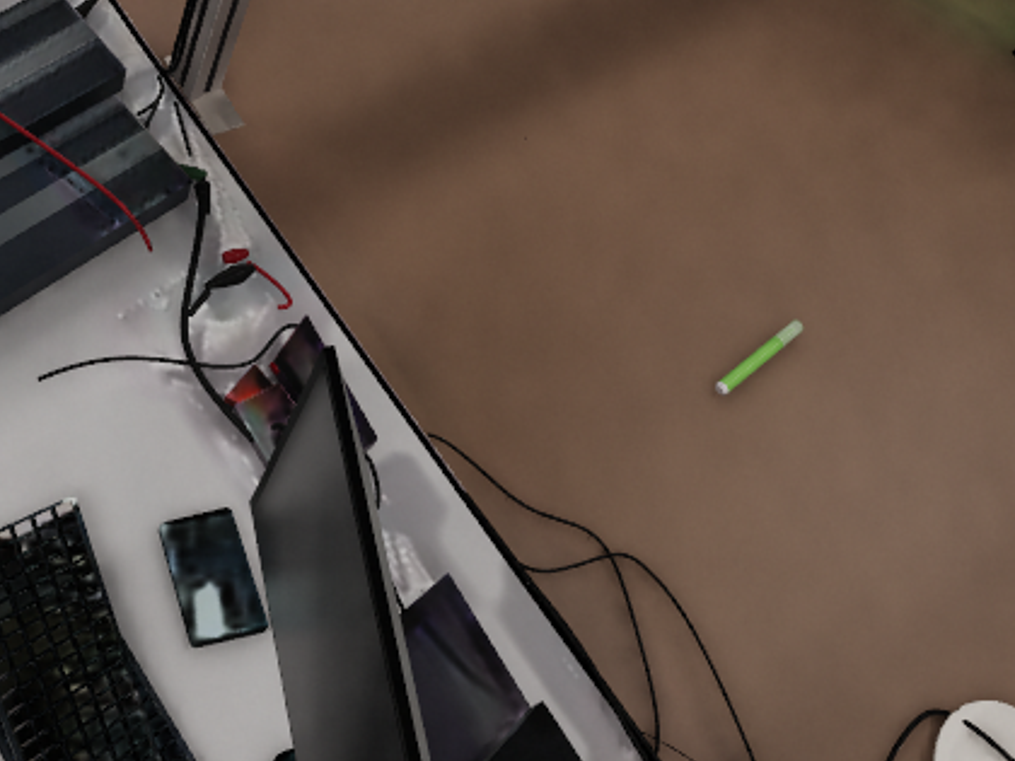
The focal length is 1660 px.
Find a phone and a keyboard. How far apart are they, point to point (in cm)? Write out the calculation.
Phone: pixel (218, 561), depth ≈ 150.3 cm
Keyboard: pixel (66, 694), depth ≈ 138.8 cm
Difference across the image ≈ 14.2 cm
Depth difference = 150.3 - 138.8 = 11.5 cm
Total distance = √(difference across the image² + depth difference²) = √(14.2² + 11.5²) = 18.3 cm
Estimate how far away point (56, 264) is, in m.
1.564
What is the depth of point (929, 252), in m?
1.874
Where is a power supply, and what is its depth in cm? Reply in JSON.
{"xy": [13, 204], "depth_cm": 158.3}
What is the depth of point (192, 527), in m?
1.511
